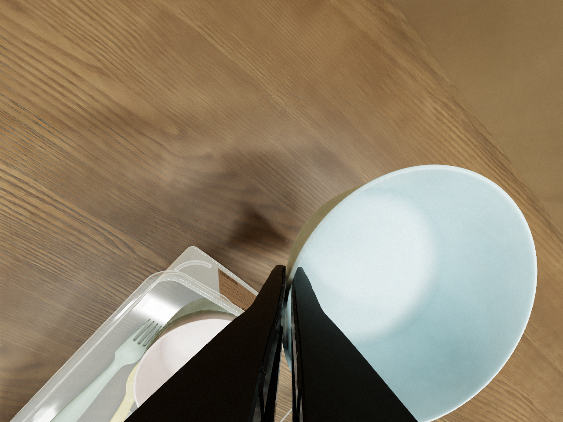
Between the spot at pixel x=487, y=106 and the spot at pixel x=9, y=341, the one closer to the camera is the spot at pixel x=9, y=341.
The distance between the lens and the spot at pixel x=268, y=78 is 23.2 cm.
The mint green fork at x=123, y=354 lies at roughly 22.9 cm from the camera.
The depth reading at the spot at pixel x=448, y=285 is 13.2 cm.
